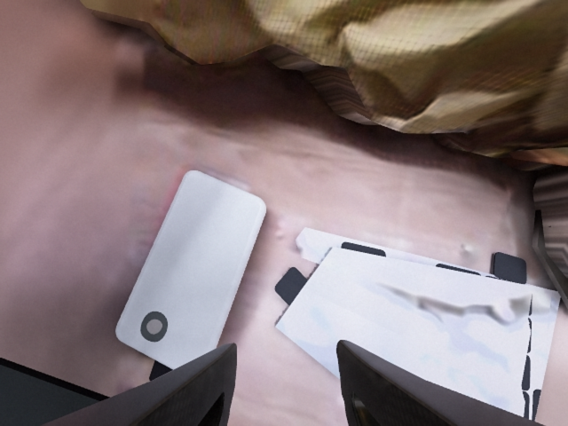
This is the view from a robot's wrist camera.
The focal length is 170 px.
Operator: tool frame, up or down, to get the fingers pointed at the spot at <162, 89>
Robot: In the tool frame, the vertical direction toward the spot at <162, 89> is up.
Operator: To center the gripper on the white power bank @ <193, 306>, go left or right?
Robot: left
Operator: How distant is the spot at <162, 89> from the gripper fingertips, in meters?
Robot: Distance is 0.261m.
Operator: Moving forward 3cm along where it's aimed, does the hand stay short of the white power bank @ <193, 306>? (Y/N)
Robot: Y.
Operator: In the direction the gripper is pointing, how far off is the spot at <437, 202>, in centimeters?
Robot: About 9.2cm.
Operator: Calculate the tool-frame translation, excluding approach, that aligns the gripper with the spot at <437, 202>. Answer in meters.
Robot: The in-plane displacement from the gripper axis to the spot at <437, 202> amounts to 0.144m right and 0.072m up.
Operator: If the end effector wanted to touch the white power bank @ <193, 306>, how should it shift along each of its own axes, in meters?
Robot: Move the gripper 0.074m left, 0.014m down and 0.073m forward.
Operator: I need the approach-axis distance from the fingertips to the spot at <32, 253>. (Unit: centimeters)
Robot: 9.6cm.
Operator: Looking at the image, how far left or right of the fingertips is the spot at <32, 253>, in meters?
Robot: For the spot at <32, 253>: 0.239m left.
